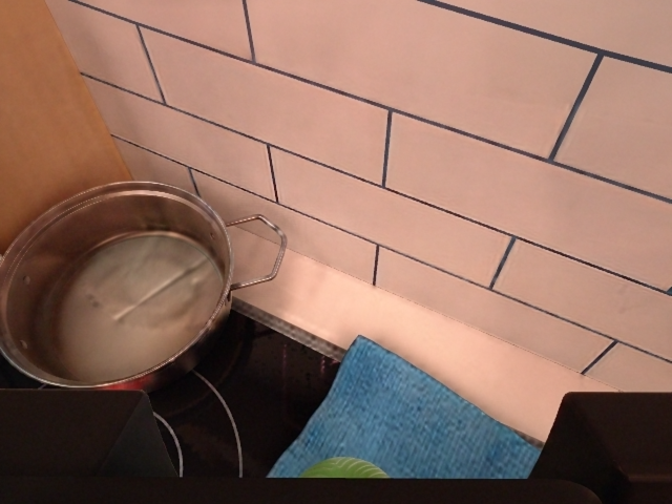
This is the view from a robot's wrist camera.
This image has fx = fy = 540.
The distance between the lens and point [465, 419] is 21.1 centimetres.
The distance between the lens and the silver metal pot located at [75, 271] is 25.9 centimetres.
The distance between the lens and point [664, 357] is 19.8 centimetres.
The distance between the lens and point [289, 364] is 23.3 centimetres.
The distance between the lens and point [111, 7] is 19.0 centimetres.
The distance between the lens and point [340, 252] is 24.9 centimetres.
